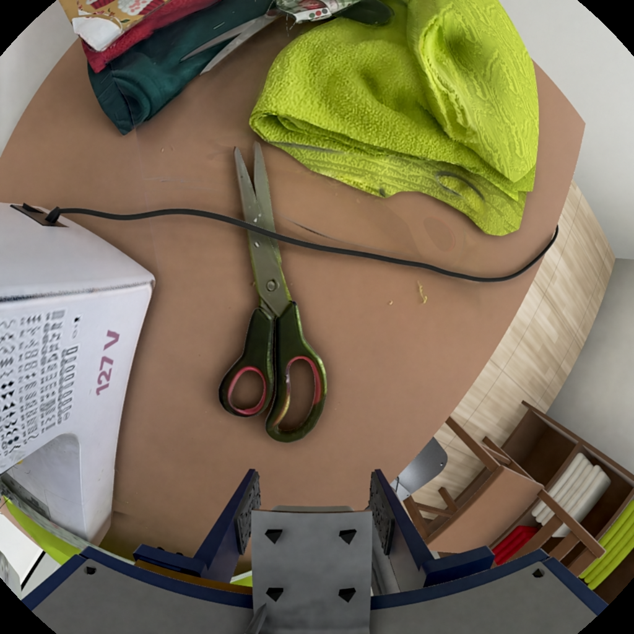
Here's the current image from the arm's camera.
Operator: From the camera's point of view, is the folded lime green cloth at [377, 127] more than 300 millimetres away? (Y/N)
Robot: N
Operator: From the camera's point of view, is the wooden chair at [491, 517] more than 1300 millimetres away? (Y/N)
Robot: N
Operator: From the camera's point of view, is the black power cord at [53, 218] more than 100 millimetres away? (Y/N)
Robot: Y
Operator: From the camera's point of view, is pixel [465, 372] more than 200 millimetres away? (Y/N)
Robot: Y
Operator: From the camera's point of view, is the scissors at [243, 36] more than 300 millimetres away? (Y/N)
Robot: N
